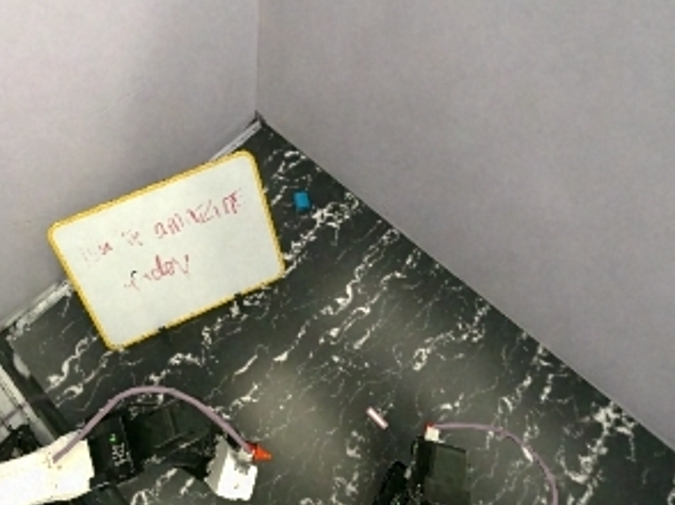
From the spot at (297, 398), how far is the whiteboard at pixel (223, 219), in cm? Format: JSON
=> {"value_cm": 34.5}
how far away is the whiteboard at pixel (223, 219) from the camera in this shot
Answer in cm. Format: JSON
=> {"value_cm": 84.0}
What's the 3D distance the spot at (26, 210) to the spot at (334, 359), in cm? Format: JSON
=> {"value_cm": 59.9}
